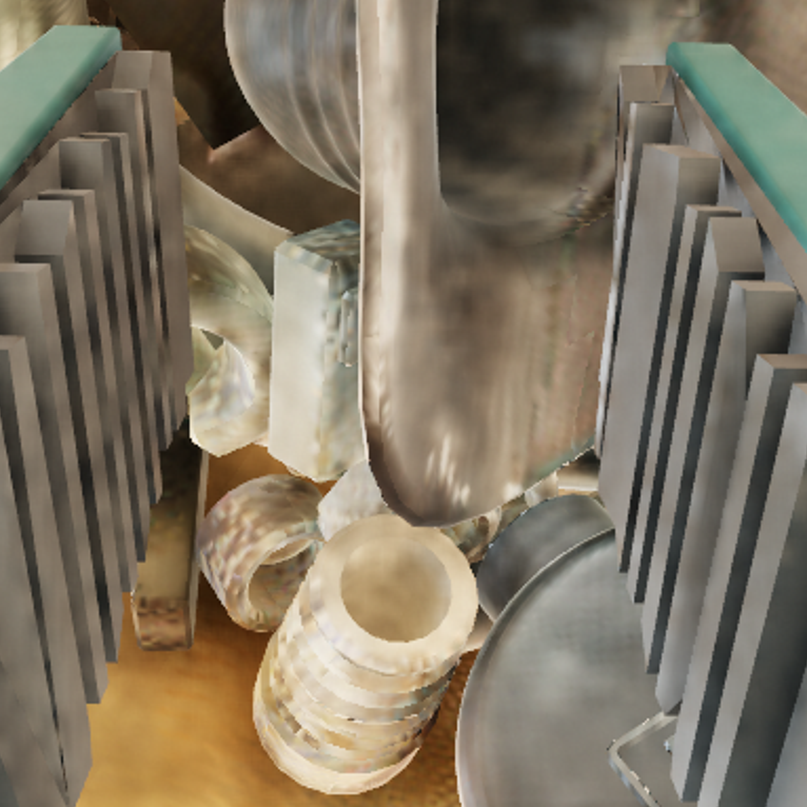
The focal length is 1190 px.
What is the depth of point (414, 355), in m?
0.095
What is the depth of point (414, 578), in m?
0.134
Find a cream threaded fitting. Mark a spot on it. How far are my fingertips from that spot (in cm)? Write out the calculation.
Where the fingertips would meet: pixel (392, 220), depth ≈ 8.1 cm
Cream threaded fitting: pixel (348, 685), depth ≈ 12.7 cm
Forward = object depth - fingertip depth = 12.7 - 8.1 = 4.6 cm
Right of the fingertips ≈ -0.6 cm
Down from the fingertips ≈ 4.3 cm
Total distance = √(forward² + right² + down²) = √(4.6² + (-0.6)² + 4.3²) = 6.3 cm
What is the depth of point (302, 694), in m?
0.134
